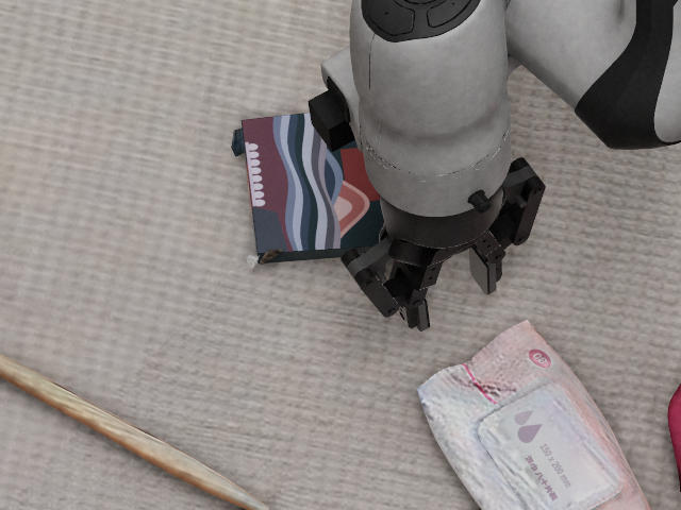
How much distance lies between the tapered wooden stick at (125,434) and the spot at pixel (583,285), point to point, in feet? Number only.
1.1
What's the distance from my viewpoint to the tapered wooden stick at (125,434), in feet? Number only.
5.7
The spot at pixel (528,500) is how far from the camera, in feet? Number only.
5.7
What distance is the spot at pixel (26,269) from the camera at, in feet? Number only.
5.9
what is distance of the spot at pixel (462,67) to the camera
Report lengths in feet. Number only.
4.8
